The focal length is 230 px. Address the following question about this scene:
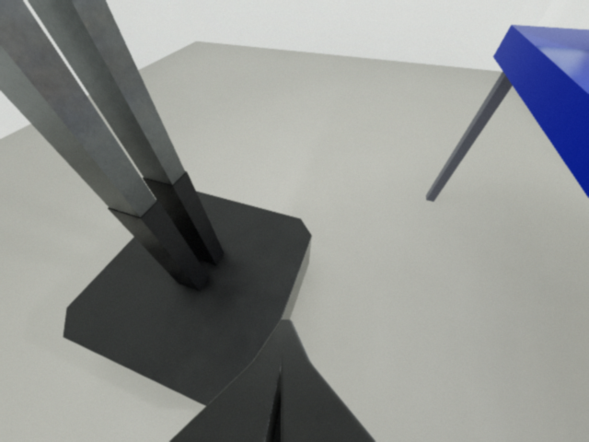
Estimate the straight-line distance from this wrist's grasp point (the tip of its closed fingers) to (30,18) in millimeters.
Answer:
403

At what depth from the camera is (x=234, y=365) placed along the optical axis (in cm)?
58.4

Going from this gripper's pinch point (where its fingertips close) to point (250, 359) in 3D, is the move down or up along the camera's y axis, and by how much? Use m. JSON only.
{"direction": "down", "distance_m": 0.310}

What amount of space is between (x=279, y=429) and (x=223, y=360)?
24.68 inches

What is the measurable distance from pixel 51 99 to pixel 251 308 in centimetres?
58.7

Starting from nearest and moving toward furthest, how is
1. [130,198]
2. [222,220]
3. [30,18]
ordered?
1. [30,18]
2. [130,198]
3. [222,220]

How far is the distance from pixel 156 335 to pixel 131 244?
356mm

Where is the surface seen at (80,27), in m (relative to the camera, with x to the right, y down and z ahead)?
(-0.267, -0.242, 0.288)

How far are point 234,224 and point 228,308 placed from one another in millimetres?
315

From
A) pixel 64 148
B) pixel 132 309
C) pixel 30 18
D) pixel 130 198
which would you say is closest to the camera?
pixel 30 18

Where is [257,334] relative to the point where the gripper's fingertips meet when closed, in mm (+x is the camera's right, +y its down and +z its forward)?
(-98, 264, 535)

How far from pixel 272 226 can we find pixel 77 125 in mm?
611

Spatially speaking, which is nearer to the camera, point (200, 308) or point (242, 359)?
point (242, 359)

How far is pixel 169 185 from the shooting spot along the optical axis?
490 mm

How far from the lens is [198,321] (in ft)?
2.131

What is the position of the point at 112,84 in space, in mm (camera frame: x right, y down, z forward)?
(-267, -201, 339)

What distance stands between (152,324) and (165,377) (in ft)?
0.476

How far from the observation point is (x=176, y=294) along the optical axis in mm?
700

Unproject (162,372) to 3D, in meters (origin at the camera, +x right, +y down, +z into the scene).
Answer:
(-0.329, 0.377, 0.575)

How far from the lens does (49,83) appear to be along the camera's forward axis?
0.878 feet

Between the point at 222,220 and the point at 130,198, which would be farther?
the point at 222,220

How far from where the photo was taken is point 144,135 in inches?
15.79

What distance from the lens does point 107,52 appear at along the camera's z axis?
1.032ft

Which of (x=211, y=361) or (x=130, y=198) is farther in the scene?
(x=211, y=361)

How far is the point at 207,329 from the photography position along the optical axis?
63.8 centimetres

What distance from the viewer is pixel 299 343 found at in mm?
69

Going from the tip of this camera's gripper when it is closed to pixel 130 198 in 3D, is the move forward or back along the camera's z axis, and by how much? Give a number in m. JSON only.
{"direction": "forward", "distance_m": 0.310}
